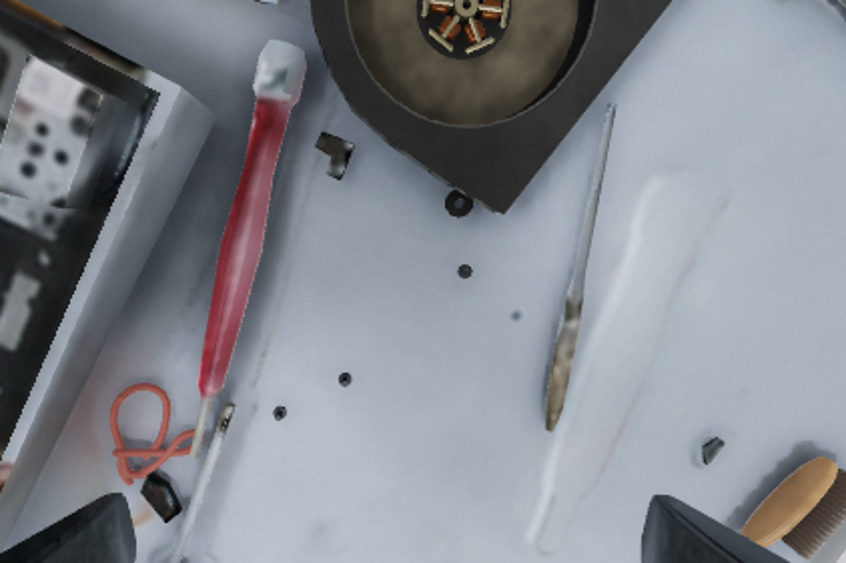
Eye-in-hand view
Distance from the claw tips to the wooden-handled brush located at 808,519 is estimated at 14.8 cm.
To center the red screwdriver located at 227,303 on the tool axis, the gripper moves 4.1 cm left and 1.7 cm up.
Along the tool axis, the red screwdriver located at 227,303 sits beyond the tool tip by 6.0 cm.
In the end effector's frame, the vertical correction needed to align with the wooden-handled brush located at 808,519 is 4.9 cm down.
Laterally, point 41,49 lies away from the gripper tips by 7.1 cm left.
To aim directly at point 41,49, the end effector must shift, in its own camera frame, up.
